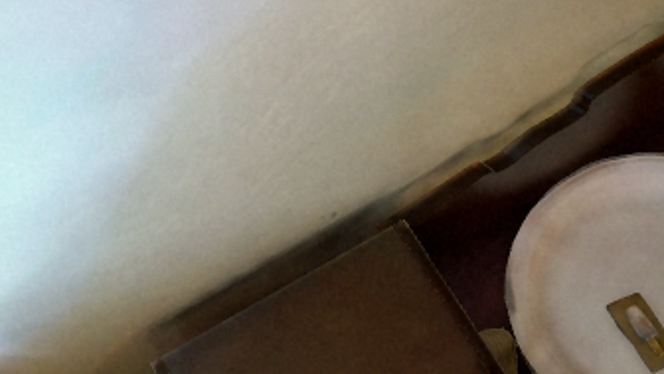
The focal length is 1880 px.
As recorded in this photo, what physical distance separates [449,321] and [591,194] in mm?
214

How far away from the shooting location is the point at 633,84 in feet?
5.29

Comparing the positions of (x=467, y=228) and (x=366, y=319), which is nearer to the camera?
(x=366, y=319)

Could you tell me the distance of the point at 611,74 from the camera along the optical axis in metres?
1.59

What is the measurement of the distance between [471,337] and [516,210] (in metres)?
0.20

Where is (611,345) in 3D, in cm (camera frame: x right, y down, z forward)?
(24.3, 13.8, 163.6)

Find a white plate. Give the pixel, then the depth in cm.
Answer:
(655, 222), 167.8 cm

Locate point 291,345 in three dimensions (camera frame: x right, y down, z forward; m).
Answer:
(-0.033, 0.130, 1.546)

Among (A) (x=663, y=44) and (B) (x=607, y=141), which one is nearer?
(A) (x=663, y=44)

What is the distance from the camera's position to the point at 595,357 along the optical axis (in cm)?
163.3

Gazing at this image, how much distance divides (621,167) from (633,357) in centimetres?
17.2

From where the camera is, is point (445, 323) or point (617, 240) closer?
point (445, 323)

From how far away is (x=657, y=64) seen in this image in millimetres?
1602

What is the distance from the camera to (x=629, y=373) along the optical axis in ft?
5.33

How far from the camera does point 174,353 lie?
1548 mm

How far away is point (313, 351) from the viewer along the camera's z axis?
60.76 inches

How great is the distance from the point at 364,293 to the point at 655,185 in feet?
0.99

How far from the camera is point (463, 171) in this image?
160.7cm
